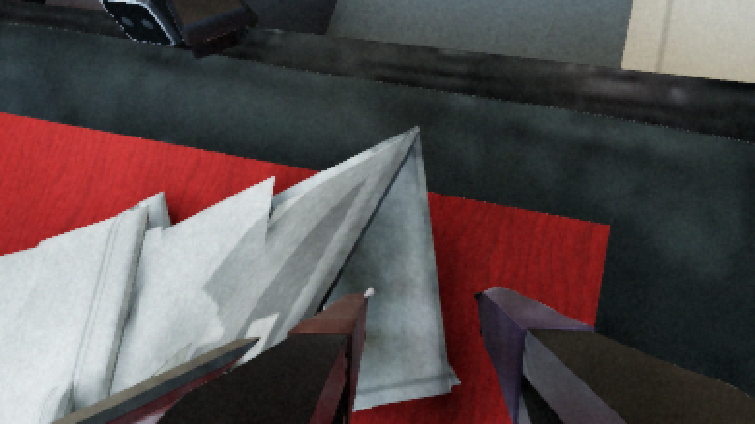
lateral gap from the gripper to the point at (273, 43) (millimetres; count right as positive) = -84
lateral gap from the gripper to the point at (90, 337) (millimetres; count right as positive) = -125
the point at (273, 43) along-axis offset from fingertips (millimetres) = 265
fingers to the point at (90, 337) forward along the approach axis (millimetres) = 61
hand-cam up/down offset from the gripper axis to the point at (90, 337) (millimetres; positive means down) = 62
